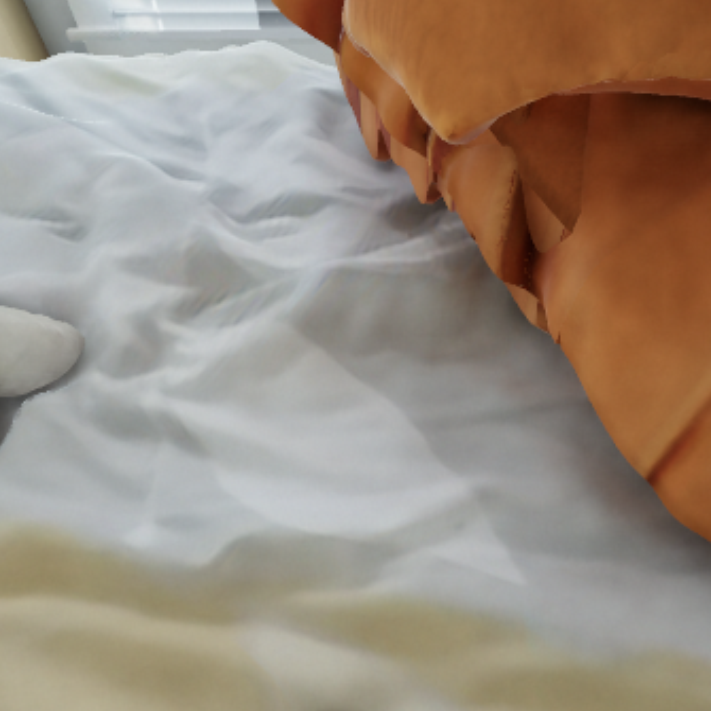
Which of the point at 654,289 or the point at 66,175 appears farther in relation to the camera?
the point at 66,175

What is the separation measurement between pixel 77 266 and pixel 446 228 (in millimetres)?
207

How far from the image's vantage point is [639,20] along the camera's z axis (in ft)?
0.38

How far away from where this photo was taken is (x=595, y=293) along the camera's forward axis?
152 mm

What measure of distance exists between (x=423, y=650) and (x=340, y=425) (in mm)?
106

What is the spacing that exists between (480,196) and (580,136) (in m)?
0.04

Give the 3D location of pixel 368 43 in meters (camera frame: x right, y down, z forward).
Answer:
(0.007, -0.088, 0.172)

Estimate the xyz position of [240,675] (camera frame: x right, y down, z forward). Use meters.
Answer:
(-0.035, 0.100, 0.130)

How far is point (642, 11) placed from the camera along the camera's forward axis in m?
0.11

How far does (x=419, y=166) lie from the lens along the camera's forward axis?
11.78 inches

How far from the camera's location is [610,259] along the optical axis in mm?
150

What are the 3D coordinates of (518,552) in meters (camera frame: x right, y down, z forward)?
(0.061, 0.073, 0.152)

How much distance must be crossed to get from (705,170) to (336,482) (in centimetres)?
16.1

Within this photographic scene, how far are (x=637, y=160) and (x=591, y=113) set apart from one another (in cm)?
3.5

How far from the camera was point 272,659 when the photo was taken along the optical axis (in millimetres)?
133

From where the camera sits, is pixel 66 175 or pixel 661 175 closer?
pixel 661 175

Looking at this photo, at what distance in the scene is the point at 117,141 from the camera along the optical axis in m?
0.41

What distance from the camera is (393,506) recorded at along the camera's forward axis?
0.551ft

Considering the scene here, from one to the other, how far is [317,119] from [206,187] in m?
0.10

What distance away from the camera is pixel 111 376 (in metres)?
0.24
